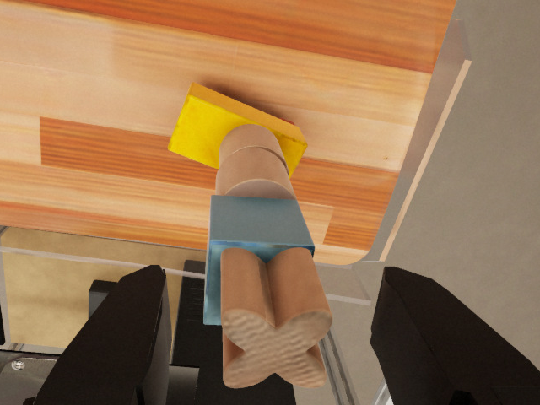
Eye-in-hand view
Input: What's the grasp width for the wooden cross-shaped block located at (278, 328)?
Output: A grasp on the wooden cross-shaped block located at (278, 328) requires a jaw opening of about 2.4 cm.
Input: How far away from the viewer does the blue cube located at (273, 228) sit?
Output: The z-distance from the camera to the blue cube located at (273, 228) is 11.8 cm.
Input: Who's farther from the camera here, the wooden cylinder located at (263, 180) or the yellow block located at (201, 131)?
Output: Comparing how far the wooden cylinder located at (263, 180) and the yellow block located at (201, 131) are from the camera, the farther is the yellow block.
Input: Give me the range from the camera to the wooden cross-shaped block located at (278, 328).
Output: In camera coordinates, the wooden cross-shaped block located at (278, 328) has a depth of 9.1 cm.
